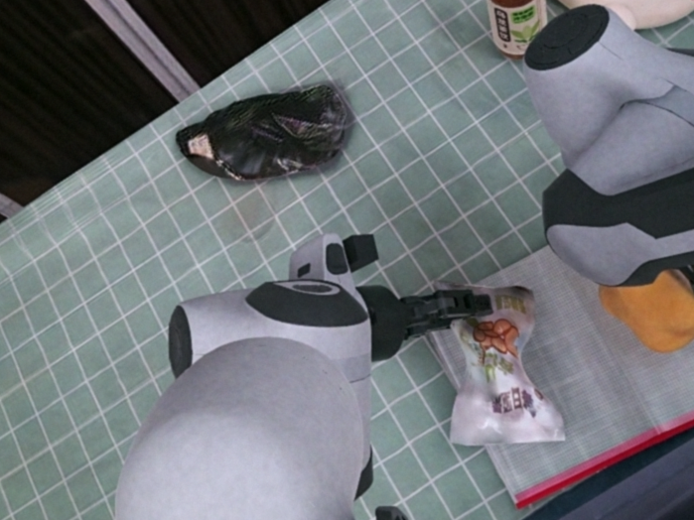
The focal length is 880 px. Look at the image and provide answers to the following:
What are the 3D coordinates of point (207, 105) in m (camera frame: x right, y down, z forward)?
(-0.186, -0.205, 1.163)

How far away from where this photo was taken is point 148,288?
1.12 metres

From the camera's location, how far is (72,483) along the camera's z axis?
42.29 inches

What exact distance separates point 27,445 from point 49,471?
0.157ft

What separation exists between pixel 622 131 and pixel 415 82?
52.0cm

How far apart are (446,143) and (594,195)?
1.633 feet

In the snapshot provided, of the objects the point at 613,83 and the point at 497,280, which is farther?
the point at 497,280

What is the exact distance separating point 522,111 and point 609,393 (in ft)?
1.15

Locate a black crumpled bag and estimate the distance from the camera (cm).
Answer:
(288, 117), 110.5 cm

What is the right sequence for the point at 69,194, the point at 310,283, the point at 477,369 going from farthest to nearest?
the point at 69,194 > the point at 477,369 > the point at 310,283

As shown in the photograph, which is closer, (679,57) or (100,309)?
(679,57)

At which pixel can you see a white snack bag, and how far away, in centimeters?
(495, 384), 90.6 centimeters

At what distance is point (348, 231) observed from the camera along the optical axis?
1.08m

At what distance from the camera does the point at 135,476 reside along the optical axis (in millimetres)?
356

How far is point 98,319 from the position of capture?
1128 millimetres

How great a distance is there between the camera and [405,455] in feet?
3.23

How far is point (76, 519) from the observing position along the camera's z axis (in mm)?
1060

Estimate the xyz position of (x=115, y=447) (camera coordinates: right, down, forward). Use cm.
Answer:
(-28.3, 22.9, 107.4)

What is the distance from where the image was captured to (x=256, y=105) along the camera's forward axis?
1116 mm
